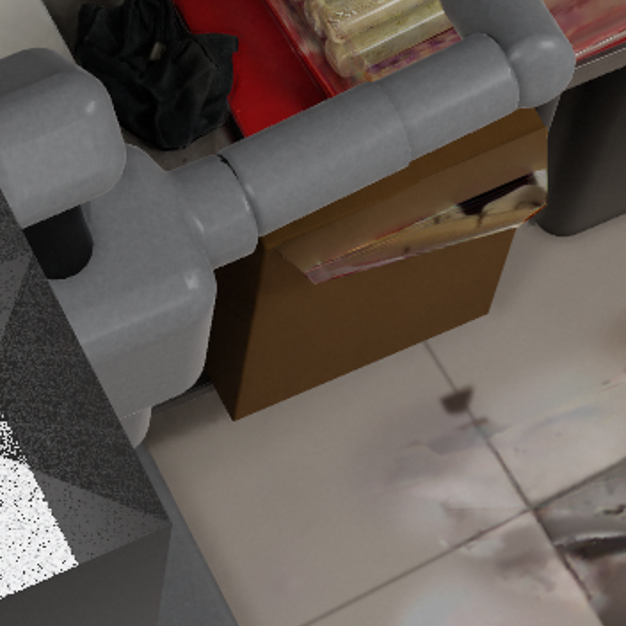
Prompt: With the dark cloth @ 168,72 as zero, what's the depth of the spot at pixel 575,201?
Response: About 2.8 feet.

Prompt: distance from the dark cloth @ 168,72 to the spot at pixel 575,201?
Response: About 3.3 feet.

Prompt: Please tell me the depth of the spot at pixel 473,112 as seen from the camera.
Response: About 10.6 feet.

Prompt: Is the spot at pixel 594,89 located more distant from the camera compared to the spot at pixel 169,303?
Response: Yes.

